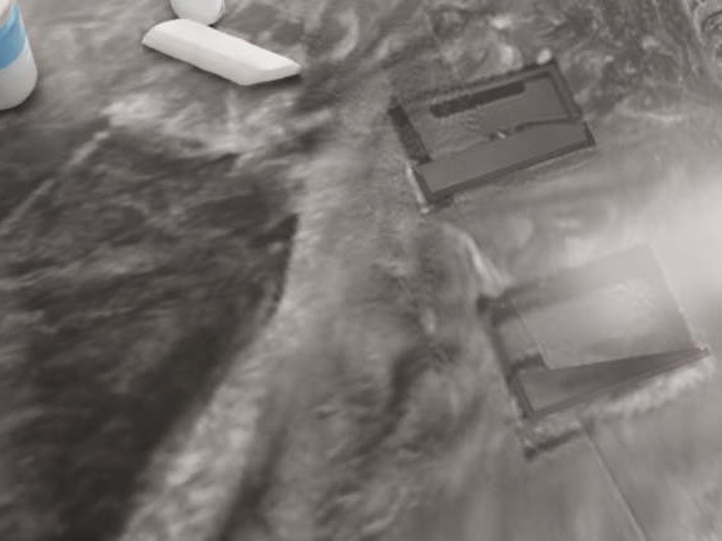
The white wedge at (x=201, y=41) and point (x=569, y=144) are 17.4 inches apart.
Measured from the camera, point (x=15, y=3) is 31.2 inches away.
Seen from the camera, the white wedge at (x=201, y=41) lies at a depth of 37.5 inches.
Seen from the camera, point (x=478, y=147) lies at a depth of 39.9 inches.
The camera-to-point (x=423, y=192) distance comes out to 38.7 inches.
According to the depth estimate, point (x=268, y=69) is 37.8 inches from the camera.
